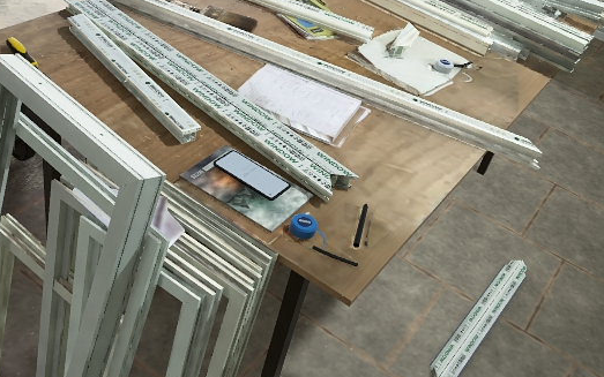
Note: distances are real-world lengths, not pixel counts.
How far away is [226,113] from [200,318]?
0.59m

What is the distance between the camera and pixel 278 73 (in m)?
1.96

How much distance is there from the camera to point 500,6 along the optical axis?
2406 mm

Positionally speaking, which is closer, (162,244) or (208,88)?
(162,244)

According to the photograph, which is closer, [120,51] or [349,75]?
[120,51]

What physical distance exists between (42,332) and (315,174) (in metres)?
0.81

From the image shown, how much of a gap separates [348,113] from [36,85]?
0.86m

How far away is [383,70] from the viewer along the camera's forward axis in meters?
2.11

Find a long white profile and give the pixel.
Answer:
(189, 22)

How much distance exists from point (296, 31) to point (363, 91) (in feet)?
1.31

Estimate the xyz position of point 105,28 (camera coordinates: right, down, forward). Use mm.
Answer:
(-566, -463, 1919)

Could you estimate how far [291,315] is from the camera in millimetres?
1699

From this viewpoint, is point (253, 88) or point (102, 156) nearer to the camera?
point (102, 156)

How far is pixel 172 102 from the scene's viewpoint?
1.70 meters

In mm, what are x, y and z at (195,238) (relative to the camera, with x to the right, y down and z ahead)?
(-227, 106, 1421)

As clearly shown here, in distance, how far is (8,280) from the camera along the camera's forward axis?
5.818ft

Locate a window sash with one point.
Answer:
(194, 303)

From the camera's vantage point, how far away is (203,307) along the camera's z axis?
131.3cm

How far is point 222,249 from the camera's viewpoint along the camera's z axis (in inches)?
54.96
